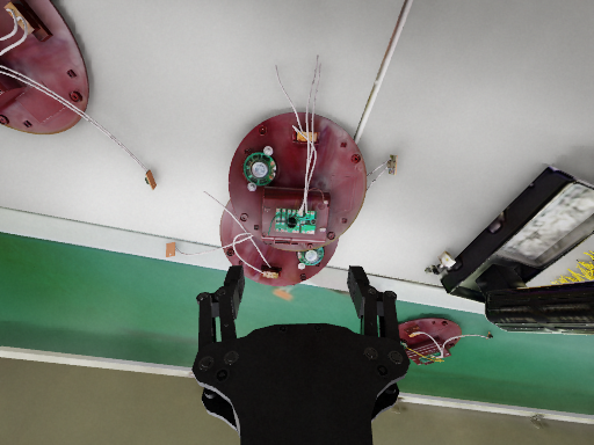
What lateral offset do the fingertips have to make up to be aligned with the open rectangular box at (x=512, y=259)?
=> right 23.7 cm
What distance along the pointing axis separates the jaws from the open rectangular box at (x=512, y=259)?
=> around 7.2 cm
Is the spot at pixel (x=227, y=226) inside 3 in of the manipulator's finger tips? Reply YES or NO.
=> NO
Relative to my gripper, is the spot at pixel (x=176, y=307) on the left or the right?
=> left
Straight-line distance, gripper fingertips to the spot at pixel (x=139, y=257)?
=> around 24.5 cm
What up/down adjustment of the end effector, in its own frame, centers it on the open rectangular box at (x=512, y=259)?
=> down 5.0 cm
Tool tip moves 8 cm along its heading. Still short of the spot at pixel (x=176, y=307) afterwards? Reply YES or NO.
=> YES
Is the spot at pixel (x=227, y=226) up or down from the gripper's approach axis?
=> down
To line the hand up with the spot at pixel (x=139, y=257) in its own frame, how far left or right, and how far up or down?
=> left 19.6 cm, then down 7.7 cm
